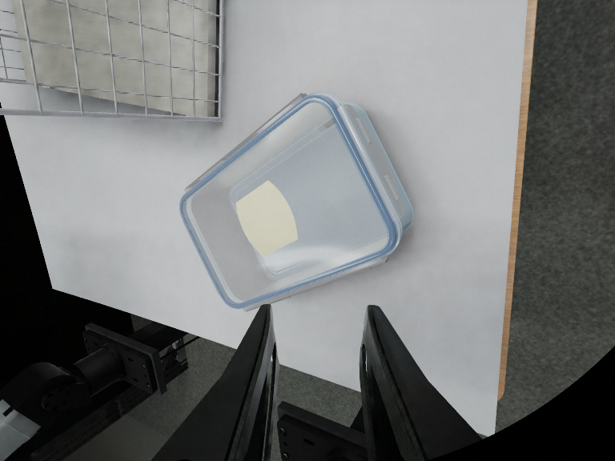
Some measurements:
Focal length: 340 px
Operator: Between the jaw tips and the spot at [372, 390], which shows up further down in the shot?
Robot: The spot at [372, 390].
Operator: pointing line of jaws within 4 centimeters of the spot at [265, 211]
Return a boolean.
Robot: False
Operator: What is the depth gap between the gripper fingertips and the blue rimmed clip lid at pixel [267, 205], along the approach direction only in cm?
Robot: 14.6 centimeters.
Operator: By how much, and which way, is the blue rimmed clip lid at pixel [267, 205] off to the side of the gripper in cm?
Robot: 3.5 centimeters to the left.
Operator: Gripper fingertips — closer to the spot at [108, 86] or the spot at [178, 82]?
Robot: The spot at [178, 82].
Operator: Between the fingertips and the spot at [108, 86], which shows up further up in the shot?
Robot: The spot at [108, 86].
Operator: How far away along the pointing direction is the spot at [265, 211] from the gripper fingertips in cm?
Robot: 14.5 centimeters.
